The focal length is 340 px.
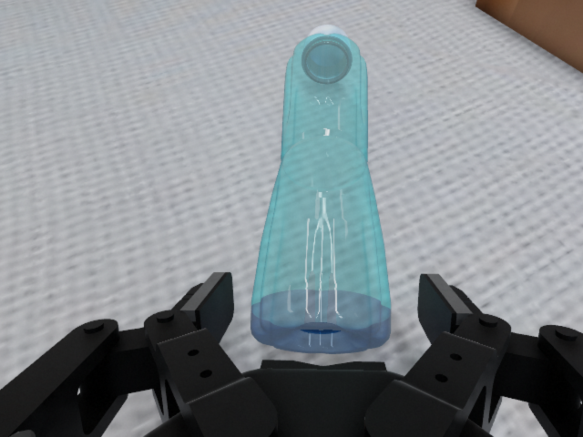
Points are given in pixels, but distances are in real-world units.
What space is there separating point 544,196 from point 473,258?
7.5 centimetres

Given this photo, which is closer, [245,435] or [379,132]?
[245,435]

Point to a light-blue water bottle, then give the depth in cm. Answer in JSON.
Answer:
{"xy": [317, 186], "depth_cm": 15.9}

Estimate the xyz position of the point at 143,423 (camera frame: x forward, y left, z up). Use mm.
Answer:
(166, 70, -98)

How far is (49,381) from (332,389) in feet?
0.21

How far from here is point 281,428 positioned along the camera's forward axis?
0.06 m

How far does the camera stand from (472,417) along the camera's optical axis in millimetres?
78

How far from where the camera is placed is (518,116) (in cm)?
25.7

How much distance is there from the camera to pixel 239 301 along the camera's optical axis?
0.639 ft

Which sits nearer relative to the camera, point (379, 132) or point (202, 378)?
point (202, 378)

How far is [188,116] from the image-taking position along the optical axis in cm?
28.2

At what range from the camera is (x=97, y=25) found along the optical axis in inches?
14.41

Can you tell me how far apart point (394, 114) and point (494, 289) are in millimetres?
153

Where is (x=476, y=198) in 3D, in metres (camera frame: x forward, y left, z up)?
(0.219, -0.125, 0.013)

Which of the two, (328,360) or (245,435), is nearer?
(245,435)

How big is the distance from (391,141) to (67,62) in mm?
310

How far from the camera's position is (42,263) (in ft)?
0.72

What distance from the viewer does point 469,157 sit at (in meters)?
0.24
